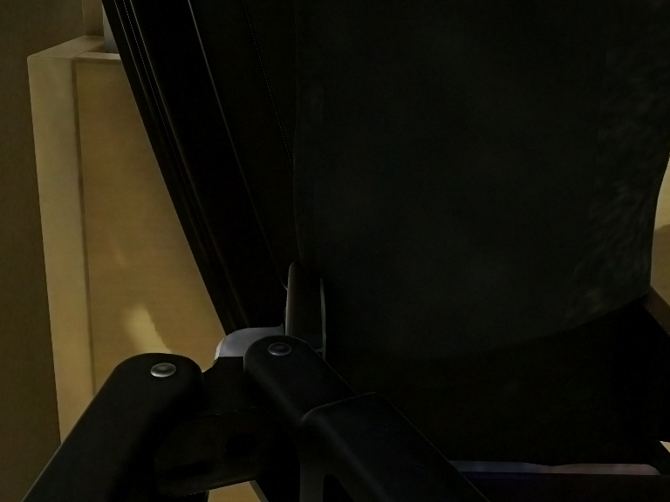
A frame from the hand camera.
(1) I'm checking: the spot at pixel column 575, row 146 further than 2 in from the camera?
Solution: yes
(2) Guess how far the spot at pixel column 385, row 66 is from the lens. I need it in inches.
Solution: 5.0 in
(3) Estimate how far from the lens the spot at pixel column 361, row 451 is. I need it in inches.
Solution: 3.5 in
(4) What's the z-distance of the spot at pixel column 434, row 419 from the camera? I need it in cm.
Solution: 15.5 cm
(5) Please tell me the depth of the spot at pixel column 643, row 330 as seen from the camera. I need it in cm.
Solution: 14.1 cm
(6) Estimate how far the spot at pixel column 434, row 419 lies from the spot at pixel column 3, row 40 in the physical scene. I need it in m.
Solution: 0.436 m
